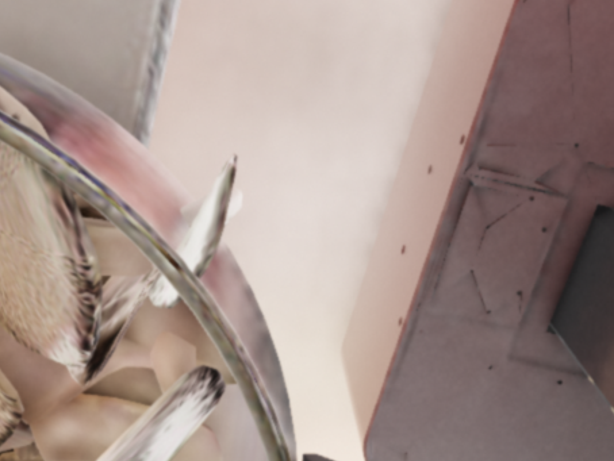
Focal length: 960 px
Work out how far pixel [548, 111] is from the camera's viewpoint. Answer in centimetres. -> 79.8 cm
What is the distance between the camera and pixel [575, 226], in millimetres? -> 838 mm
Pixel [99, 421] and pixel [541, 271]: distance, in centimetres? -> 71.5 cm
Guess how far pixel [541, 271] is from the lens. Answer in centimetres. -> 84.9 cm
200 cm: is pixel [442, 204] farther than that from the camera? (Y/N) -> N
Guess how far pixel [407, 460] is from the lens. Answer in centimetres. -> 90.2 cm
